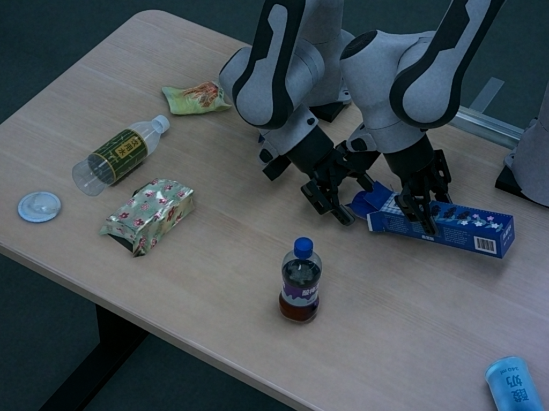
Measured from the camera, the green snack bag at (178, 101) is 6.6 feet away.
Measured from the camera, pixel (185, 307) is 5.6 feet away.
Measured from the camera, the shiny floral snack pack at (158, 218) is 5.9 feet away.
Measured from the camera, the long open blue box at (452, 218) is 5.7 feet away.
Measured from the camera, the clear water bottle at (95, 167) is 6.0 feet away.
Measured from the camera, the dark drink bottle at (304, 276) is 5.2 feet away.
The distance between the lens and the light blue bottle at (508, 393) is 5.0 feet.
